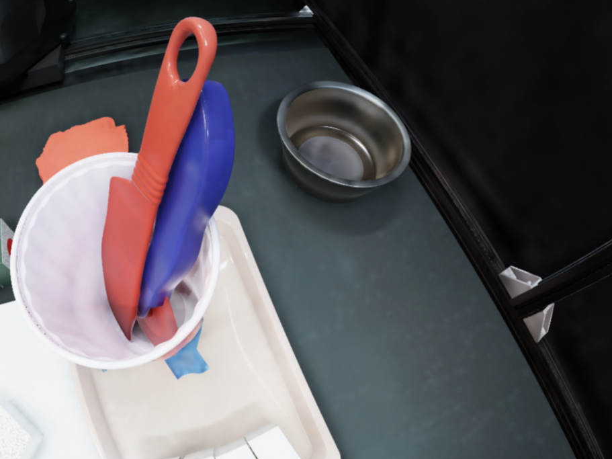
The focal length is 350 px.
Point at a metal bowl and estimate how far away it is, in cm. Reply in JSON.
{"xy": [322, 137], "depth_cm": 35.2}
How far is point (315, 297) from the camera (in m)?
0.261
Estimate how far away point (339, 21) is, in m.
0.452
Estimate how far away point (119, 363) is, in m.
0.101
